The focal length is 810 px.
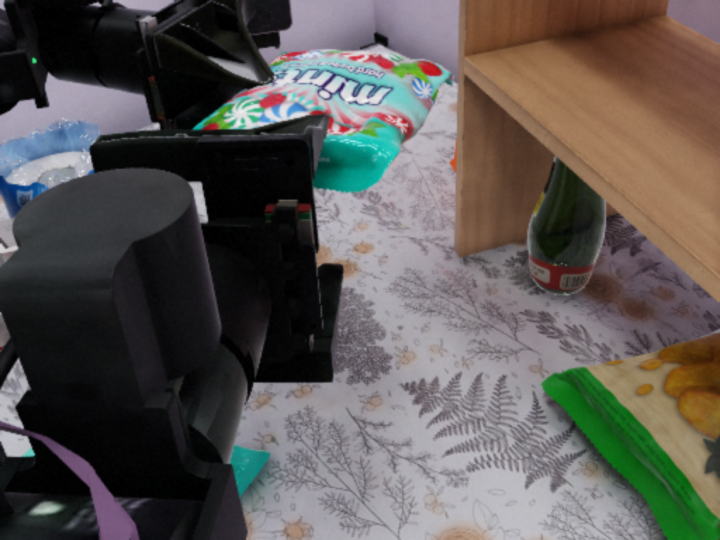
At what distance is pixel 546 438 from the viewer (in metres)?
0.635

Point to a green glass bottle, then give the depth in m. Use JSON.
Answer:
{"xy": [568, 198], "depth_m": 0.695}

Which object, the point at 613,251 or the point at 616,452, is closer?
the point at 616,452

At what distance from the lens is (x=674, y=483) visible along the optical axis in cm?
52.9

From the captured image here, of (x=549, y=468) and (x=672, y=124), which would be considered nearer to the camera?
(x=672, y=124)

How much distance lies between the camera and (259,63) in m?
0.505

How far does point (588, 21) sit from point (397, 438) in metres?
0.394

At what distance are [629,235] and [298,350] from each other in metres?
0.536

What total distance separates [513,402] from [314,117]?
0.339m

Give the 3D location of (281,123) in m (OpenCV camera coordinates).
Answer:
(-0.040, -0.076, 0.417)

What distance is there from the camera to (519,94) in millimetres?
622

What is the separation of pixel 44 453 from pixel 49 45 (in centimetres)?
39.7

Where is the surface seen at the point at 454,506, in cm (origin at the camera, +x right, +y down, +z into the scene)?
(7.0, 17.4, 59.2)

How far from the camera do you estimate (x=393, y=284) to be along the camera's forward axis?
79.3 centimetres

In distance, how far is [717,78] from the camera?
62.7 cm

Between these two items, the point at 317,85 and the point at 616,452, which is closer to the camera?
the point at 317,85

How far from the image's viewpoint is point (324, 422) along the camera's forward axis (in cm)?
66.2

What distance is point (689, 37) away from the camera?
68.9 centimetres
